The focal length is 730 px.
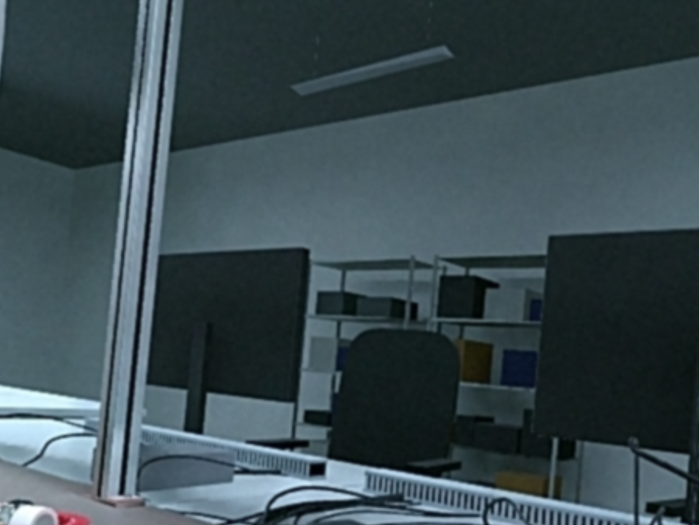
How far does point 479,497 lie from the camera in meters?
1.100

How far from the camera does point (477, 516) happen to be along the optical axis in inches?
42.72

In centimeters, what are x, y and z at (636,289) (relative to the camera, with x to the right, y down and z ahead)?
(46.2, 4.6, 113.7)

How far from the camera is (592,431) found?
3.728 feet

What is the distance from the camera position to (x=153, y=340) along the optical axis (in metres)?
1.970

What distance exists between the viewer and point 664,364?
3.552ft

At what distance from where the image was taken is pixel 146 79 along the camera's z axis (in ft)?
3.383

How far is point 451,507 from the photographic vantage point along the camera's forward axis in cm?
112.7

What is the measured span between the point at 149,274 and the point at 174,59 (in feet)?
0.957

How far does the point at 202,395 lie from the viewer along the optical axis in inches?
70.18

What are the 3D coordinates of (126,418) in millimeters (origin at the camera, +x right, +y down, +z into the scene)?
(-288, 210, 972)

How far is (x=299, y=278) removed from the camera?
1.655 metres

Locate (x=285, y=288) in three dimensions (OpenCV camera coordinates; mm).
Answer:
(-138, 67, 1674)
